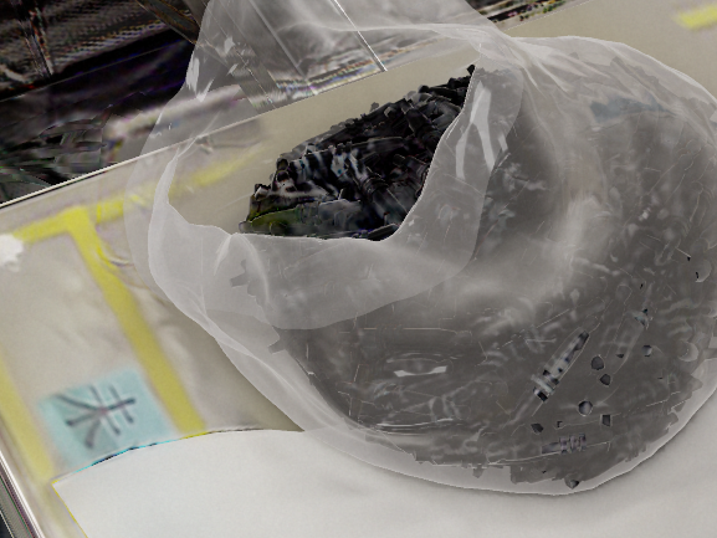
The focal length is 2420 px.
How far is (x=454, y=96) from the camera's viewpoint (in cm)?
105.6

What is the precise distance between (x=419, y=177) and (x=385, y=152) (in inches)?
1.13

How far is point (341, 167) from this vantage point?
1.04 m

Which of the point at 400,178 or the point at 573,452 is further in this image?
the point at 400,178

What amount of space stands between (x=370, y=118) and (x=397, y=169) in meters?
0.04

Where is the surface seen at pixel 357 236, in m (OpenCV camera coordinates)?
(-0.001, -0.013, 1.000)

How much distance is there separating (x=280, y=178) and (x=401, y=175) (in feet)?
0.18

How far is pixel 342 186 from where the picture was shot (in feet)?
3.39

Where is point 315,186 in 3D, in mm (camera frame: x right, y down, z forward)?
(-19, -35, 1036)

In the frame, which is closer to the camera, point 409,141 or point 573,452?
point 573,452

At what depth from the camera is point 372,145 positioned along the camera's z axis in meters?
1.04

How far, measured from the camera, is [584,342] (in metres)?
0.95

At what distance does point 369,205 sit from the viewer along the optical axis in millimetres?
1019

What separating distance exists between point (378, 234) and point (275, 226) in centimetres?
5.1

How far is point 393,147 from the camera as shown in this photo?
40.86 inches

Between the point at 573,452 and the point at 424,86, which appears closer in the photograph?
the point at 573,452

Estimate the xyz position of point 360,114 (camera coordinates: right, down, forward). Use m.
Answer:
(0.001, -0.067, 1.057)

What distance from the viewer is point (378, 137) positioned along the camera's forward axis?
104.7 centimetres

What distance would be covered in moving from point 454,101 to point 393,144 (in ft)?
0.12

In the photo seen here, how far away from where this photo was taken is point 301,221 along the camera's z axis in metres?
1.02

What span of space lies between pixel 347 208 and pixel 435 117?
0.201 ft
